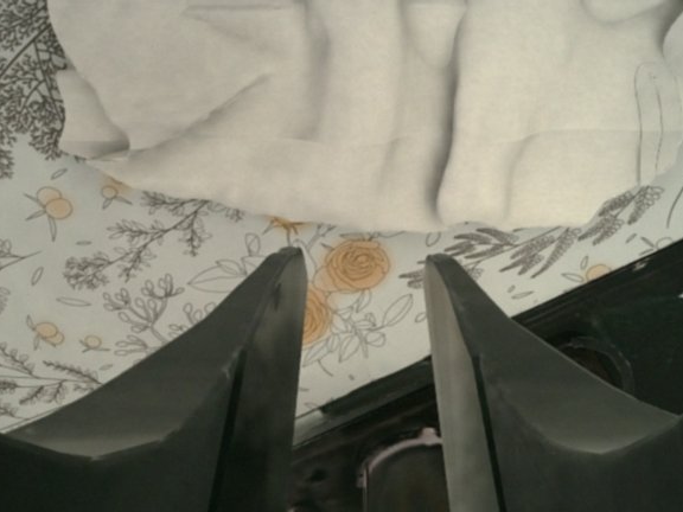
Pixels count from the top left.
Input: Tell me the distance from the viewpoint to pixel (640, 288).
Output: Somewhere near 0.329 m.
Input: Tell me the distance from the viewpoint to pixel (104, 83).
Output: Somewhere near 0.244 m.
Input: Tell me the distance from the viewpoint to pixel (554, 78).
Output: Somewhere near 0.248 m.
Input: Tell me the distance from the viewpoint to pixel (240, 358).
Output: Somewhere near 0.095 m.
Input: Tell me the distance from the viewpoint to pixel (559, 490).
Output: Somewhere near 0.061 m.
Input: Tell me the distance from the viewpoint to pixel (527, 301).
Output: Somewhere near 0.337 m.
